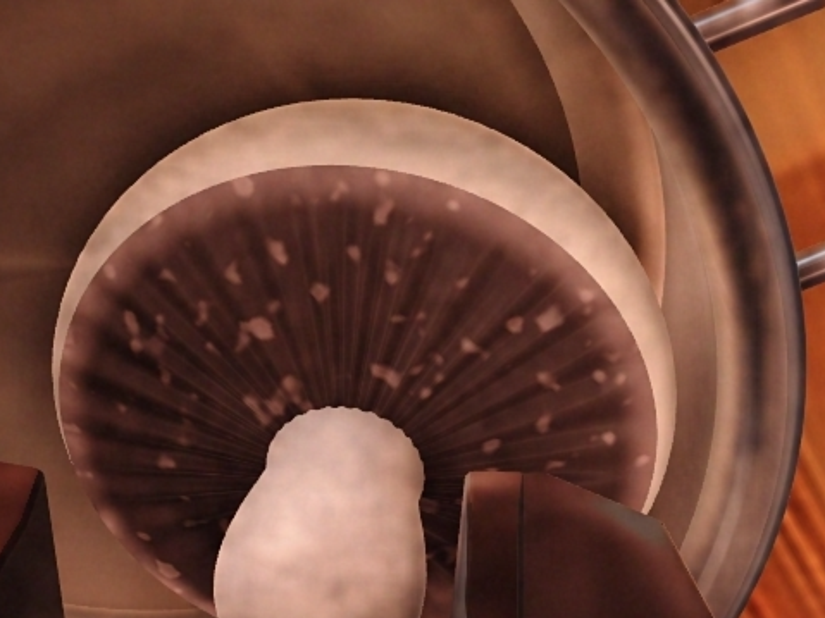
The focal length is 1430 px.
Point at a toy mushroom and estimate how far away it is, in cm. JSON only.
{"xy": [305, 405], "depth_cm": 9.7}
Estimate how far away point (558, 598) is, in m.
0.071
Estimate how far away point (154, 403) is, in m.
0.100
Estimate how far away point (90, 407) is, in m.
0.102
